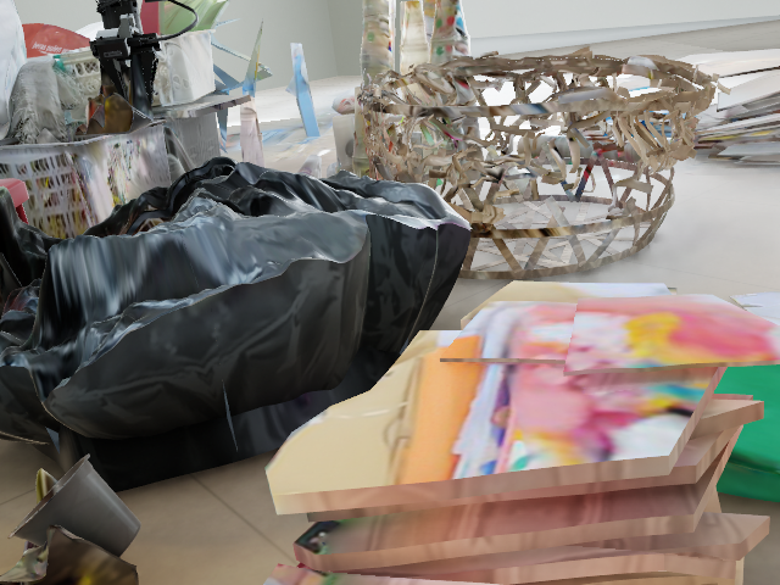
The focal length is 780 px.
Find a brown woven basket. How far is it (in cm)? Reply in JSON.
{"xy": [574, 100], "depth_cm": 109.2}
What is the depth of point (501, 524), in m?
0.446
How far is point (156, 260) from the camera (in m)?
0.781
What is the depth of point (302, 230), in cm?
80.8
